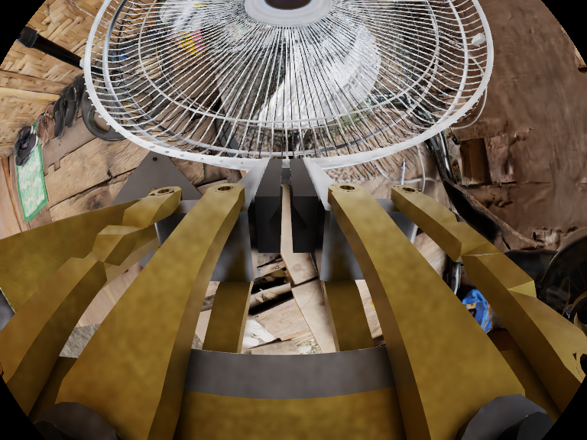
Taking depth into account, what's the distance between the surface at (100, 342) and the black footwear @ (71, 117)?
Answer: 1381 mm
Taking depth into account, what's the distance between the surface at (77, 228) and the surface at (264, 217)?
Answer: 544 mm
Taking depth into account, what's the distance between the surface at (383, 196) and the surface at (402, 339)?
Answer: 370 mm
Taking depth into account, what's the distance between the surface at (329, 228) and the surface at (483, 85)?
Answer: 213 mm
Compare the depth of the black footwear @ (71, 117) and the surface at (264, 217). Which is farther?
Answer: The black footwear @ (71, 117)
What distance is the surface at (402, 339) from the camera at?
Answer: 17 mm
How far off is the surface at (77, 228) from whoever took this picture?
Answer: 345 mm
